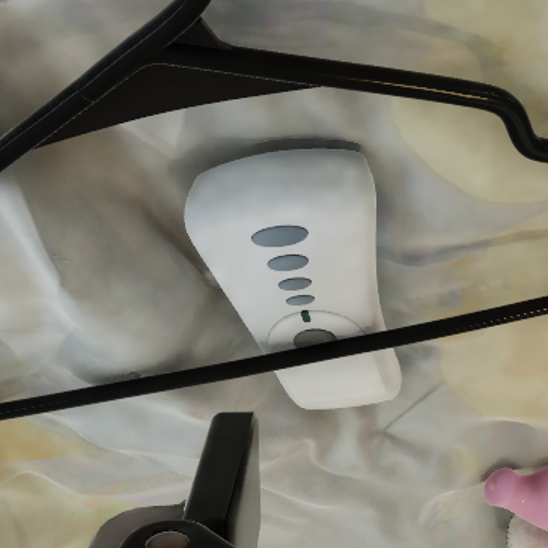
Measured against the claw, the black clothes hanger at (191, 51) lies left.
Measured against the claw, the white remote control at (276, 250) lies left.
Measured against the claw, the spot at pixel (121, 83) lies left.
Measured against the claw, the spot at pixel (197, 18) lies left.
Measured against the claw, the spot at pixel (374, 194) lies left.
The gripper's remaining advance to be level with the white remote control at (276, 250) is 12.7 cm.
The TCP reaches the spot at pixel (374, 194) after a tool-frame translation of 1.5 cm left, 2.0 cm up and 12.6 cm forward.
